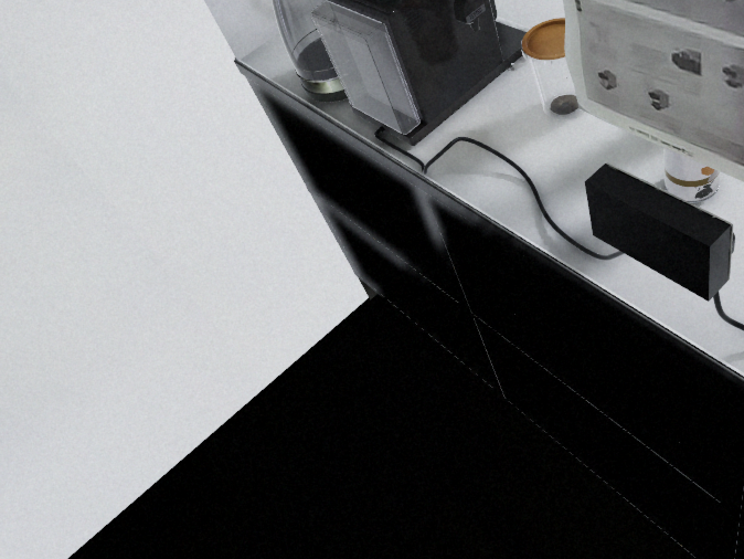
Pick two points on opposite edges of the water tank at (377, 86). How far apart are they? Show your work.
Physical span ≈ 21.9 cm
Opposite edges: (341, 5), (397, 131)
Span in the image = sqrt((397 - 341)^2 + (131 - 5)^2) = 138 px
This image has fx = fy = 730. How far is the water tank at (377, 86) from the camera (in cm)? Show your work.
Distance from the camera = focal length * physical span / span in the image = 730 * 21.9 / 138 = 115.8 cm
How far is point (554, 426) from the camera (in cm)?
156.2
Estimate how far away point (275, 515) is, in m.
1.85
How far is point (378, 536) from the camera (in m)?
1.74
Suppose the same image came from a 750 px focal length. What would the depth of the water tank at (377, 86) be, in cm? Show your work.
Distance from the camera = focal length * physical span / span in the image = 750 * 21.9 / 138 = 119.0 cm
